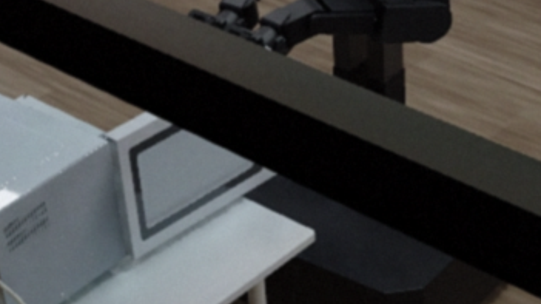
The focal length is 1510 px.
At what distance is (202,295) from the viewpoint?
255.0 cm

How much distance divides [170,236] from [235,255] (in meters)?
0.123

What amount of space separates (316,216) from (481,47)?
131.7 centimetres

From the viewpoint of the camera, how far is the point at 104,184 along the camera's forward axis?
99.10 inches

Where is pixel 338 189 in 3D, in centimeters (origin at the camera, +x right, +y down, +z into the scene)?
(6.7, 3.7, 149.1)

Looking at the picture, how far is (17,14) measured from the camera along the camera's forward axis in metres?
1.842

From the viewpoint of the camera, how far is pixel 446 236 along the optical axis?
1409 millimetres

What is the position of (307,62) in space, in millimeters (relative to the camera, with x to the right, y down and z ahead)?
(114, -276, 4685)

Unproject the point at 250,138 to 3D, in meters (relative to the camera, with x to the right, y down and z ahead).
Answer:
(-0.021, -0.014, 1.574)

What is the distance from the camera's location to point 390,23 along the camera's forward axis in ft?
9.921

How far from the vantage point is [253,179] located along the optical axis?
2.777 m

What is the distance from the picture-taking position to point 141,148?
8.333 ft

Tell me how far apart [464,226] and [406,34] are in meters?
1.662

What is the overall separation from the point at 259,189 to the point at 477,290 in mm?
581

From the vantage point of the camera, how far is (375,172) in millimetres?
1506

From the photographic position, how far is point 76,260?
8.275 feet
